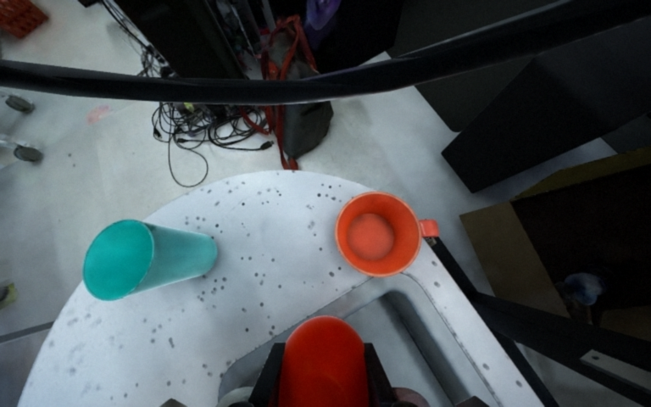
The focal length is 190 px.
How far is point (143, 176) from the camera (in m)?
0.888
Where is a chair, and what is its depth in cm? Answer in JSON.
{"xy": [26, 154], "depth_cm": 93.0}
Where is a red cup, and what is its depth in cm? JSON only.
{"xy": [376, 251], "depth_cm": 16.2}
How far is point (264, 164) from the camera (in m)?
0.839
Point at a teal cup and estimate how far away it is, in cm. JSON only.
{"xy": [124, 260], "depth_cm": 13.8}
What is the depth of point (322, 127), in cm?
76.7
